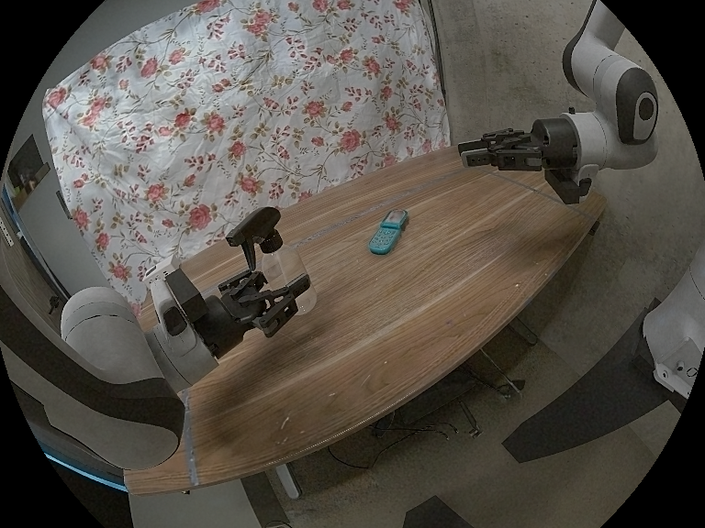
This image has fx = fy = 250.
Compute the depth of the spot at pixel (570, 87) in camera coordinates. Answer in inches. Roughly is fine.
17
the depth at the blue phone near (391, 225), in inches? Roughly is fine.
22
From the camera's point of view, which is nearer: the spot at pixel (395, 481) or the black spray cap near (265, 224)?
black spray cap near (265, 224)
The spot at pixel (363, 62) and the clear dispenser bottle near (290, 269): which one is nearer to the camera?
clear dispenser bottle near (290, 269)
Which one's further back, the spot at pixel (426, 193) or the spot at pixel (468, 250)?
spot at pixel (426, 193)
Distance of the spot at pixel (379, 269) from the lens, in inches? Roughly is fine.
20
